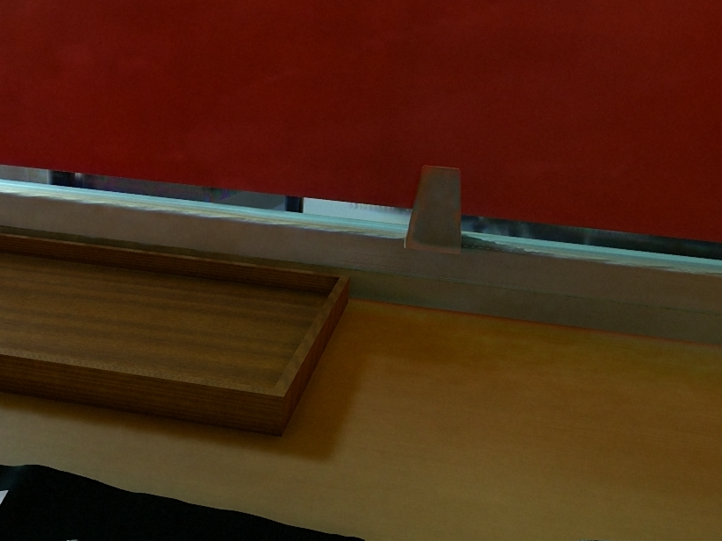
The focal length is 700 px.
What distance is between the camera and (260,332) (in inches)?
20.55

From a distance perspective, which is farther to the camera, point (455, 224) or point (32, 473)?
point (455, 224)

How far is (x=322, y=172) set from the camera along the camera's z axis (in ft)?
2.188

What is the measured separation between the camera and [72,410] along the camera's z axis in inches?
15.94

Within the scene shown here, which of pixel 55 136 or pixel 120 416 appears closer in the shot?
pixel 120 416

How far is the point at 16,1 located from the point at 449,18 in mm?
416

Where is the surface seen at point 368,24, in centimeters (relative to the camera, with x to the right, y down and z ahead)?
(0.6, -22.1, 62.4)

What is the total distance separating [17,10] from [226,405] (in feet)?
1.627

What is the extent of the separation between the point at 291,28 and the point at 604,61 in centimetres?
27.6

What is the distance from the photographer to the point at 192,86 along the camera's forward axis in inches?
26.03

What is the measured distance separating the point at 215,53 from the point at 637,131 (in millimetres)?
387

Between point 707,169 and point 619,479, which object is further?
point 707,169

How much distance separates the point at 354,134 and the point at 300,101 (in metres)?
0.060

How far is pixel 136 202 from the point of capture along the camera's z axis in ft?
2.324

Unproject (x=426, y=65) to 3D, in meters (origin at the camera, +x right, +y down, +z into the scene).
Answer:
(0.059, -0.184, 0.627)

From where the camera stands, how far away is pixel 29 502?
0.308 metres

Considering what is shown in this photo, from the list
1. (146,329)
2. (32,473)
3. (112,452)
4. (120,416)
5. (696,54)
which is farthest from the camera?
(696,54)

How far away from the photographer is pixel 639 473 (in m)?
0.398

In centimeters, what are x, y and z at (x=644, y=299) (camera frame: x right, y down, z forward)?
(24.5, 2.5, 62.1)

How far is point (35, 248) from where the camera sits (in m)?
0.648

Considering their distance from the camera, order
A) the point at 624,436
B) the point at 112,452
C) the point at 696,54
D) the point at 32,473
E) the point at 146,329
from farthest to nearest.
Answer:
the point at 696,54 > the point at 146,329 > the point at 624,436 > the point at 112,452 > the point at 32,473

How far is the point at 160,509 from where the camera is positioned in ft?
1.034

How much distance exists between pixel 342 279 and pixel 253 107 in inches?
7.49
